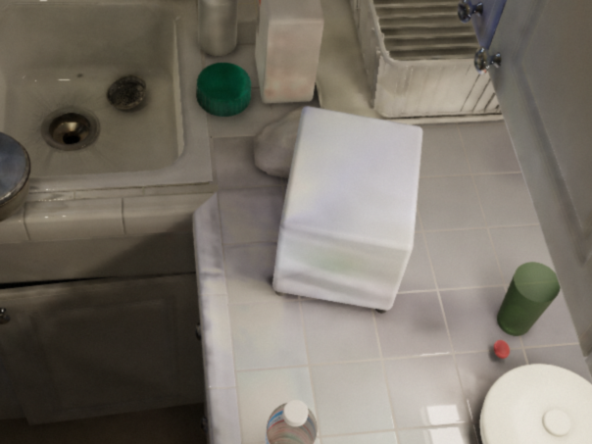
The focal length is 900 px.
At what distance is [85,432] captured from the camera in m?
2.20

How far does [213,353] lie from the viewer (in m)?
1.35

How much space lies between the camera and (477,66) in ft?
3.28

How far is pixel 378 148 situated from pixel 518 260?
0.34 metres

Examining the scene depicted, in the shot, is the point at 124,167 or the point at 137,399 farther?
the point at 137,399

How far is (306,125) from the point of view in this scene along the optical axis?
1.35 meters

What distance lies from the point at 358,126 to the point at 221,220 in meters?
0.29

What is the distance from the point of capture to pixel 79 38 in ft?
5.96

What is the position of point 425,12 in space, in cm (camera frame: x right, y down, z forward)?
(25.8, -41.8, 179.9)

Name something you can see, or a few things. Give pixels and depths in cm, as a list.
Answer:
- white boxy appliance (358,172): 130.7 cm
- sink cabinet door (136,334): 182.2 cm
- white box (287,59): 154.2 cm

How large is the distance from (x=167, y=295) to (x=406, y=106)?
22.53 inches

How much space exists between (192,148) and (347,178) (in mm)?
371

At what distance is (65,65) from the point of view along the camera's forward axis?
1869 mm

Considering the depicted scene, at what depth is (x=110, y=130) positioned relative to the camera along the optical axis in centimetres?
182.6

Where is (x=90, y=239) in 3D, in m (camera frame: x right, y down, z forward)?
(-0.349, 0.030, 1.533)

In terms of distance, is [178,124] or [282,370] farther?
[178,124]

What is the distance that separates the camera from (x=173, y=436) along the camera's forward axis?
87.32 inches

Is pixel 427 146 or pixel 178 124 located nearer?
pixel 427 146
